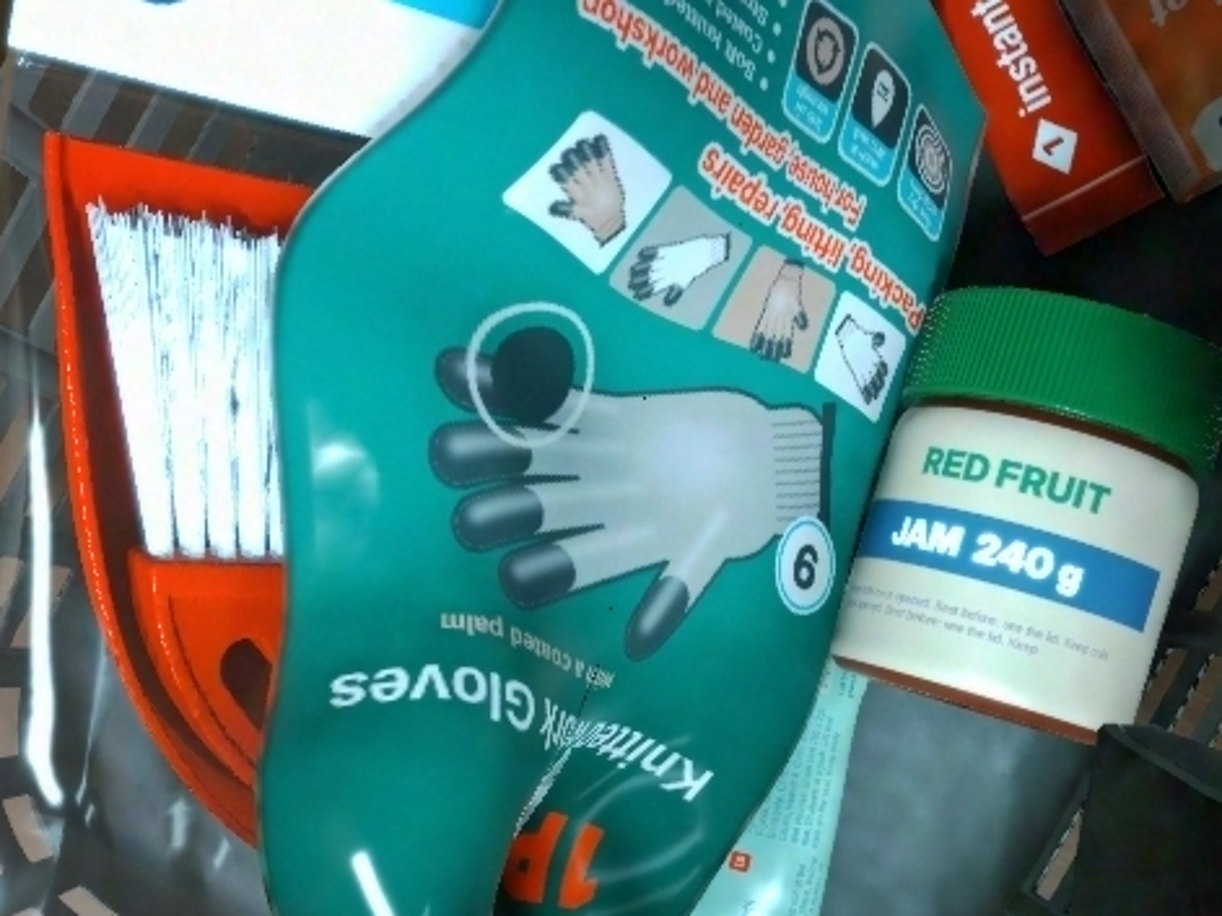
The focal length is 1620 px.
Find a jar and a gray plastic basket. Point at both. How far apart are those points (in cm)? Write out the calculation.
Jar: pixel (958, 556), depth ≈ 32.8 cm
Gray plastic basket: pixel (1207, 268), depth ≈ 38.7 cm
Gap in the image plane ≈ 10.2 cm
Depth gap = 38.7 − 32.8 = 5.9 cm
Straight-line distance = √(gap in the image plane² + depth gap²) = √(10.2² + 5.9²) = 11.8 cm
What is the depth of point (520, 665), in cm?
28.5
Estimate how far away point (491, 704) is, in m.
0.28
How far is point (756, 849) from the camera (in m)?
0.36
